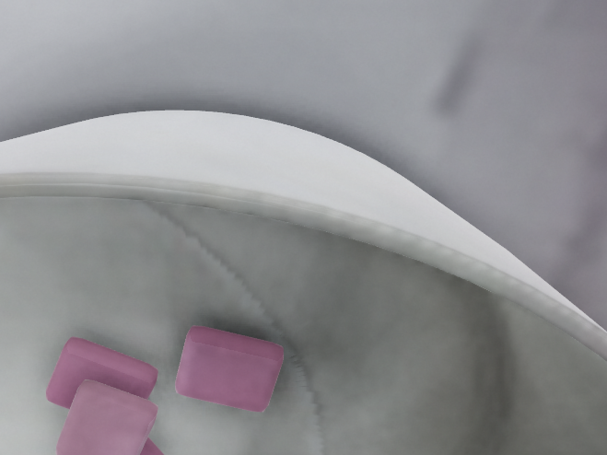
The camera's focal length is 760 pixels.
- distance camera the surface at <474, 348>
Measure in mm.
= 113
- i need the depth for the surface at <4, 425>
Measure in mm.
= 123
- Let me know the depth of the surface at <157, 122>. Measure in mm.
= 76
- Tell me the distance from the viewpoint to the surface at <523, 325>. Measure in mm.
= 98
- which one is more distant the surface at <470, 52> or the surface at <341, 357>
= surface at <341, 357>
- What is the depth value of the surface at <531, 133> in mm?
= 99
